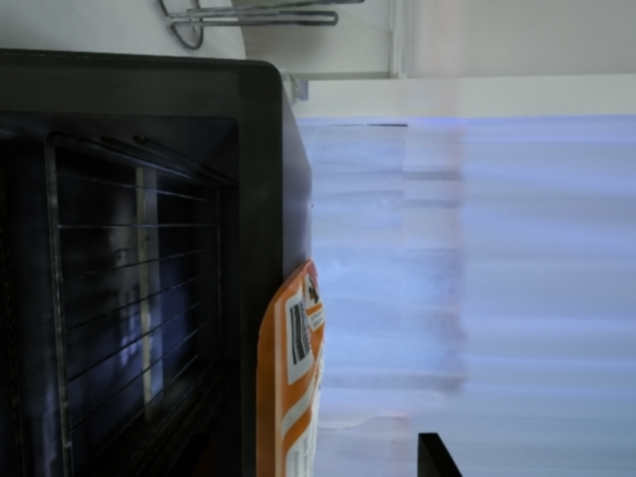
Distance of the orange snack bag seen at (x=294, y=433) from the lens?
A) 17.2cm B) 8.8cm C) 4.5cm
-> B
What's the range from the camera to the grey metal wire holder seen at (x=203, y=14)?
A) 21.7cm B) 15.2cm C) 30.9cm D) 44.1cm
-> C
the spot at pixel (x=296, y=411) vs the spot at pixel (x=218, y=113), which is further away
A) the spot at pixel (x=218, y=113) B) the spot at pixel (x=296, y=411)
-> A
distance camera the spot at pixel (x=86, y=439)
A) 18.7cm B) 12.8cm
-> A
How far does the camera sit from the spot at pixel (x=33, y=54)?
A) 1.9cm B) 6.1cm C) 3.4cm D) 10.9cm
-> D
